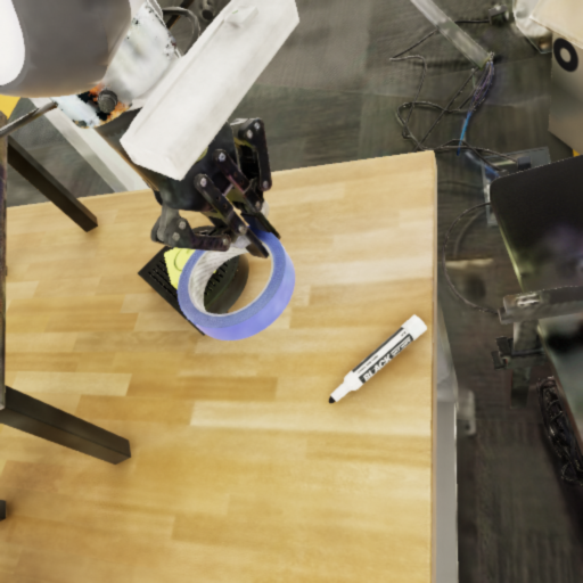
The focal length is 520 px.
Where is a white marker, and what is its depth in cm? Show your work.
Pixel: (375, 358)
Endpoints: (329, 402), (421, 321)
Apparent span = √((421 − 329)² + (402 − 321)²) = 123 px
Actual span ≈ 11.6 cm
Depth = focal length × actual span / apparent span = 520 × 11.6 / 123 = 49.0 cm
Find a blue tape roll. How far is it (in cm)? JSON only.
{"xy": [246, 323], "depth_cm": 42.6}
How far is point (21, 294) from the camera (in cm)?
73.7
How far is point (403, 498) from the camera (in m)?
0.44
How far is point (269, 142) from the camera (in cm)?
185.1
